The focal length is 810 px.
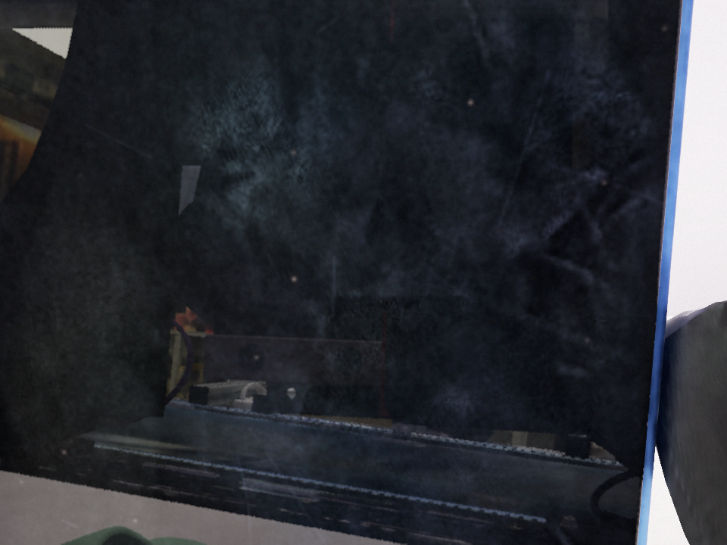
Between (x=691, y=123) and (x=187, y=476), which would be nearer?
(x=187, y=476)

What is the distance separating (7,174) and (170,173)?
16 millimetres

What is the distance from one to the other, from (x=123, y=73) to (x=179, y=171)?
10 mm

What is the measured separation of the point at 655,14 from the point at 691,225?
0.336 metres

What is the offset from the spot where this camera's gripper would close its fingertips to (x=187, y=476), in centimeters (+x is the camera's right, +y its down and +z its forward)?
(-1.3, 1.8, 0.2)

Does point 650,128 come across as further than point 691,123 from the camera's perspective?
No

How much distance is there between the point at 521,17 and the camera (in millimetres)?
74

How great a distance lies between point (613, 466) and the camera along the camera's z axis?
0.083 meters

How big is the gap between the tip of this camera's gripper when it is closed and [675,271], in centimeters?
35.0

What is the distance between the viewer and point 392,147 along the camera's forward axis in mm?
77

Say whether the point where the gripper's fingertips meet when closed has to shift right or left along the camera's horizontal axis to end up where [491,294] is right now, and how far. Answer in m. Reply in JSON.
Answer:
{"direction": "right", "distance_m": 0.018}

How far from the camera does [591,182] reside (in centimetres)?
7.7

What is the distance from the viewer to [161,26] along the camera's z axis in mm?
75

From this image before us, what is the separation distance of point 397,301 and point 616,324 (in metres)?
0.021

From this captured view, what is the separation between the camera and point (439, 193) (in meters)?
0.077

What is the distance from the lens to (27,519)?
0.288 feet

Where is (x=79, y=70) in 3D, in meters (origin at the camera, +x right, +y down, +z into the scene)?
(-0.027, -0.019, 0.077)

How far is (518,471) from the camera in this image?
8.4 centimetres

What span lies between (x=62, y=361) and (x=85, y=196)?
18 mm

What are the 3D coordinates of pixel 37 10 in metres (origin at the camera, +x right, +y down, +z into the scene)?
(-0.030, -0.024, 0.076)

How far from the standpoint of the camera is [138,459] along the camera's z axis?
0.281 ft

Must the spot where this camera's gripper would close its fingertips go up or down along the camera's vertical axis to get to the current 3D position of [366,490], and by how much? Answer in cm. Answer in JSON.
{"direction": "down", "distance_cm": 1.9}

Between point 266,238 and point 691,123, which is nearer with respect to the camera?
point 266,238

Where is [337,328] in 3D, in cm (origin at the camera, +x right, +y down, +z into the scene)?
(-0.3, 0.6, 8.1)
